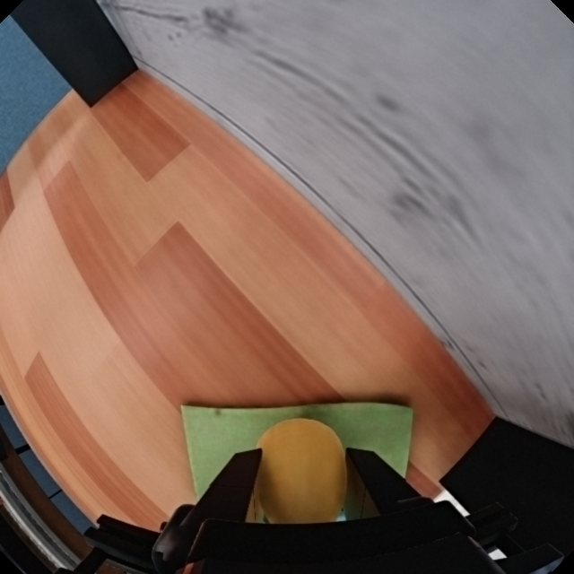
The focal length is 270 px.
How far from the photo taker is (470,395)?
0.363ft

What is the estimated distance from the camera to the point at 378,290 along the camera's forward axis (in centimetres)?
11.7

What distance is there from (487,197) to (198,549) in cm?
6.7

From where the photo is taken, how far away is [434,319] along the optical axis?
0.337ft

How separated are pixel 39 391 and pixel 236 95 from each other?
0.202 m

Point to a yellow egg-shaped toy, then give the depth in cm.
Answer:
(285, 492), 5.4 cm

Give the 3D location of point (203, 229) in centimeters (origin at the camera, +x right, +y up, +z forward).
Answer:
(-4.0, 2.7, 12.1)

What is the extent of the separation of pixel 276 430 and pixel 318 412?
31mm

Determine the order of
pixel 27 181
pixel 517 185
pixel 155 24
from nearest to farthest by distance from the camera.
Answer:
pixel 517 185 < pixel 155 24 < pixel 27 181

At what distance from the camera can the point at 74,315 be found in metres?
0.116

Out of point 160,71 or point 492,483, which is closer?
point 492,483

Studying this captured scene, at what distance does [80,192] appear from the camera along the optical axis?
12.5 cm

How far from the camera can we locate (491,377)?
88 mm

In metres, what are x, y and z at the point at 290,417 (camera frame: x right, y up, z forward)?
(0.001, -0.057, 0.107)

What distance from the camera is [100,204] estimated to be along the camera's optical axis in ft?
0.405

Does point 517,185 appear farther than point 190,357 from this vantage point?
No

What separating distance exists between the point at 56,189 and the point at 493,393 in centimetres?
28.3

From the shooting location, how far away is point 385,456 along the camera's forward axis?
0.340 feet
